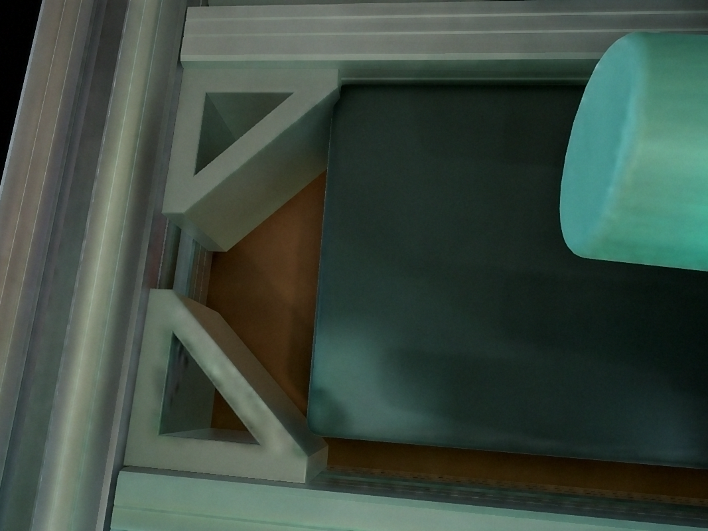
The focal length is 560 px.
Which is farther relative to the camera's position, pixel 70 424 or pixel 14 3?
pixel 14 3

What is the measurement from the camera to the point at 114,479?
10.8 centimetres

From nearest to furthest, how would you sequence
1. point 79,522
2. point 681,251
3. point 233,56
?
point 681,251 < point 79,522 < point 233,56

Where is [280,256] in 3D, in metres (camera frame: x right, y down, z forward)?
(-0.021, -0.003, 0.157)

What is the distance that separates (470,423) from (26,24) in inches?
5.78

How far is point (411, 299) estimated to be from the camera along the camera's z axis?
0.12m

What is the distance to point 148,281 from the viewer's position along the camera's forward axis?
0.387 ft

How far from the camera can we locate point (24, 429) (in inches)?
4.69

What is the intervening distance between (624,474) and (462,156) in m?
0.09

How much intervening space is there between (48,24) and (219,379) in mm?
96

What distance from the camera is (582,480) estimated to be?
5.42 inches

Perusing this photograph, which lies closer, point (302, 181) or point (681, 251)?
point (681, 251)

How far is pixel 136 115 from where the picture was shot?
125mm

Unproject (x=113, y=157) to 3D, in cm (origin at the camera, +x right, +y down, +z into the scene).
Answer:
(-5.3, -2.4, 12.3)

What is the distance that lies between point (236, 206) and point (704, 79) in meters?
0.10

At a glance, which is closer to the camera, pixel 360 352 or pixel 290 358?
pixel 360 352

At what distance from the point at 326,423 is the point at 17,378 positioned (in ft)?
0.21

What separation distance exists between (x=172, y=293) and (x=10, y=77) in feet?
0.25

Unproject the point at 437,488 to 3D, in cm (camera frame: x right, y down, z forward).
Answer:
(1.7, 4.5, 11.5)

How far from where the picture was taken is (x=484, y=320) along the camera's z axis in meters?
0.12

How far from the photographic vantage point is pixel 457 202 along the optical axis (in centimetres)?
12.2

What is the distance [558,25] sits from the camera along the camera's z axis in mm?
121

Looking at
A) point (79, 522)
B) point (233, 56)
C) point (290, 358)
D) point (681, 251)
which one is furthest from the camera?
point (290, 358)
